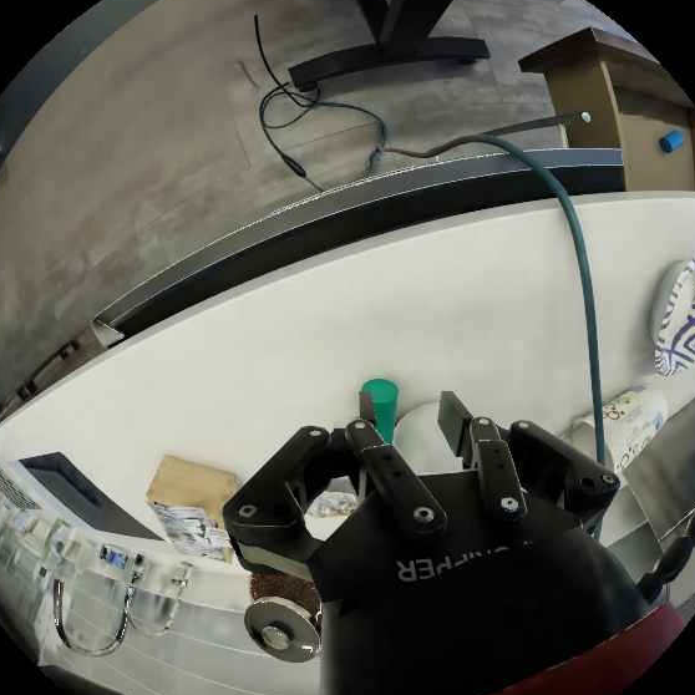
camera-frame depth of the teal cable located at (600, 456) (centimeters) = 17.8
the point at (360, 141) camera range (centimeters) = 82.0
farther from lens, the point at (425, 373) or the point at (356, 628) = point at (425, 373)
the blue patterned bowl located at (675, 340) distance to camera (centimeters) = 20.3
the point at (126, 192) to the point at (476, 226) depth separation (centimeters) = 67.0
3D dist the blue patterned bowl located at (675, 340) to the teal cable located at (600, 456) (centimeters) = 20.9
